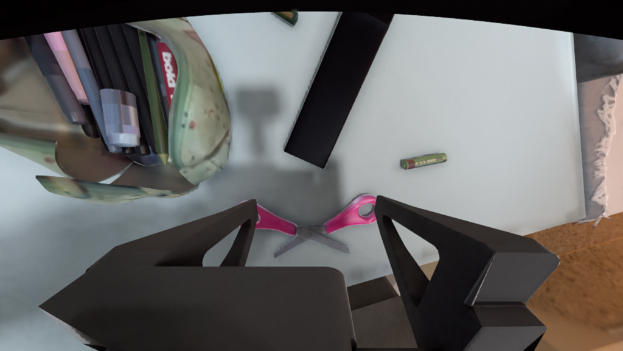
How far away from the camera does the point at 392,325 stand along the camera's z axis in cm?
27.9

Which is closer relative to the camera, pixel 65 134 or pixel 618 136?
pixel 65 134

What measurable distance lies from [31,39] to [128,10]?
0.24 meters

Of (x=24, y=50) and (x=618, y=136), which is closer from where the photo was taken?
(x=24, y=50)

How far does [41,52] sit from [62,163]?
0.08 metres

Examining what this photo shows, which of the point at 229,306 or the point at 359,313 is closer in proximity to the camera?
the point at 229,306

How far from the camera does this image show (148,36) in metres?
0.14

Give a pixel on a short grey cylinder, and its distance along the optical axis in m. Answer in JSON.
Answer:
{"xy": [120, 118], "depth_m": 0.142}

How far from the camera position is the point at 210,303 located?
42mm

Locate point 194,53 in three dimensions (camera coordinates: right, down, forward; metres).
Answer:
(-0.087, -0.091, 0.134)

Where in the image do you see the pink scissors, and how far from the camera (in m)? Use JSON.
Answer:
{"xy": [265, 215], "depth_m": 0.182}

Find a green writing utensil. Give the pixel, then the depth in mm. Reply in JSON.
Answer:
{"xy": [157, 125], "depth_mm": 148}

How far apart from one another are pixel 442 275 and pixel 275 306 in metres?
0.06

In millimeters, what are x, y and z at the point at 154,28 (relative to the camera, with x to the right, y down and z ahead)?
(-109, -102, 125)

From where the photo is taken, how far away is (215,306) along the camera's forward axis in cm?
4.2

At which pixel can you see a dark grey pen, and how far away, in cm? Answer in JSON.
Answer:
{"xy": [37, 48], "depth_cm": 13.1}

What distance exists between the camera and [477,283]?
2.10 inches

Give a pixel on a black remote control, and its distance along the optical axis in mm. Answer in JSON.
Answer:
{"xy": [337, 93], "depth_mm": 168}

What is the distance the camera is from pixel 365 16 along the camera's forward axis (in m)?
0.16

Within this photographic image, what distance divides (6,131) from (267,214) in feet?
0.61

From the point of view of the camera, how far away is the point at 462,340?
0.191 ft

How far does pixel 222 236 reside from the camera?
8.3cm
